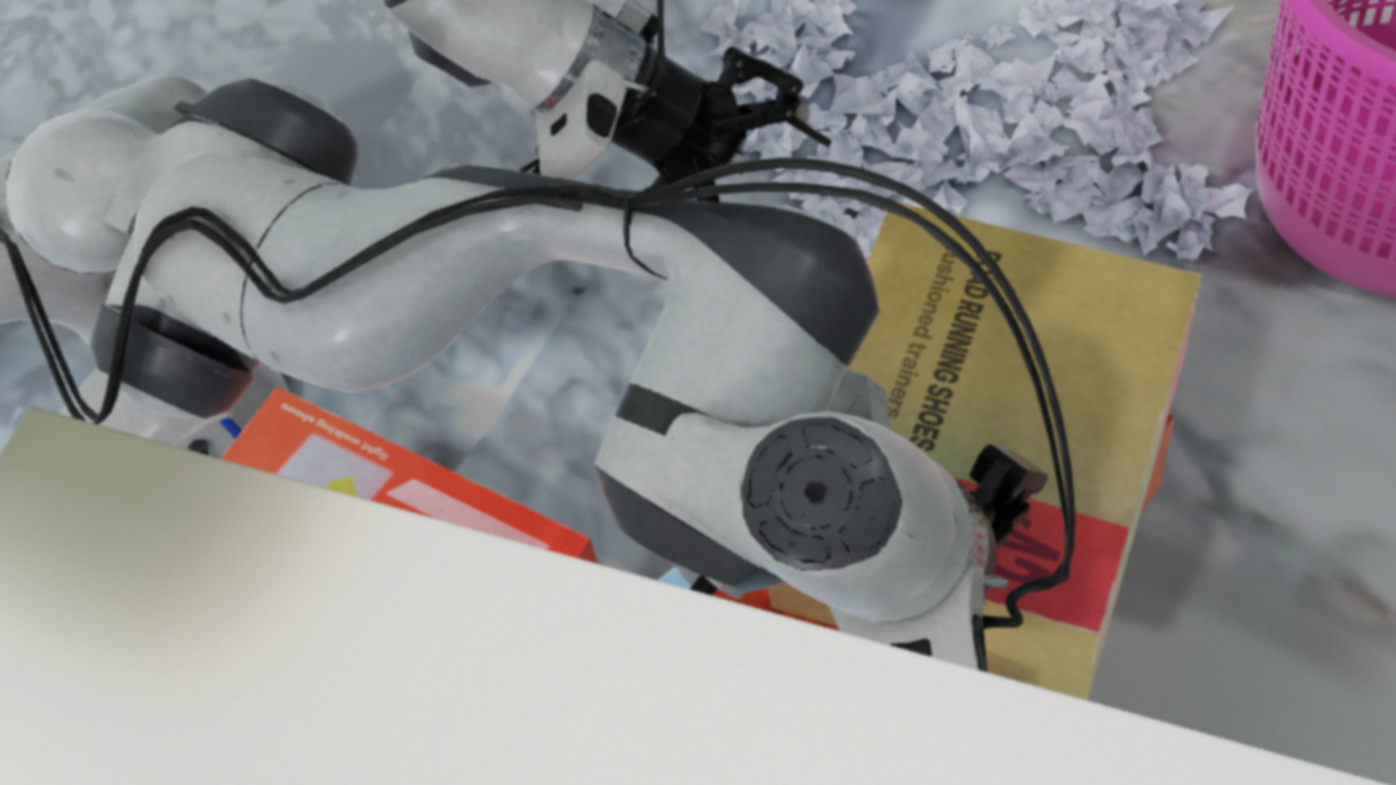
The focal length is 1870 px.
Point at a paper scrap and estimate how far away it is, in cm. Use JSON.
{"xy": [1196, 194], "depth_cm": 175.3}
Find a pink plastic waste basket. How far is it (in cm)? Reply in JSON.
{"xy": [1363, 109], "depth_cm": 178.9}
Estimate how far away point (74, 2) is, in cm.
207.1
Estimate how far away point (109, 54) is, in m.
2.019
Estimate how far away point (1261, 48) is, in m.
1.850
